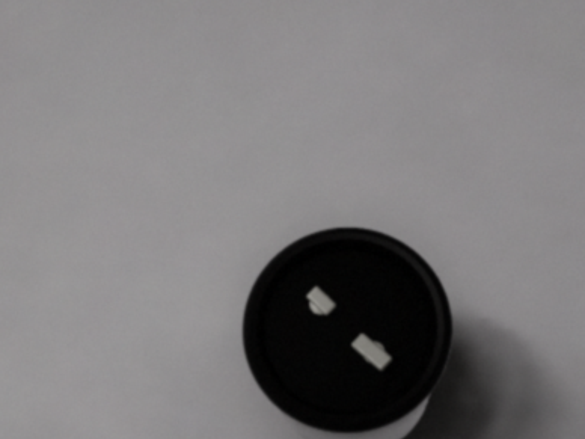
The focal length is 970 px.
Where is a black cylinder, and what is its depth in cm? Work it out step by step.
Position in the image: (388, 346)
Opposite edges: (250, 290), (437, 383)
Apparent span = √((437 − 250)² + (383 − 290)²) = 209 px
True span ≈ 2.8 cm
Distance = focal length × true span ÷ apparent span = 970 × 2.8 ÷ 209 = 13.0 cm
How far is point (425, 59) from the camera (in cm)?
18.8
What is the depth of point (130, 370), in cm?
17.6
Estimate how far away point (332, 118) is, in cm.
18.5
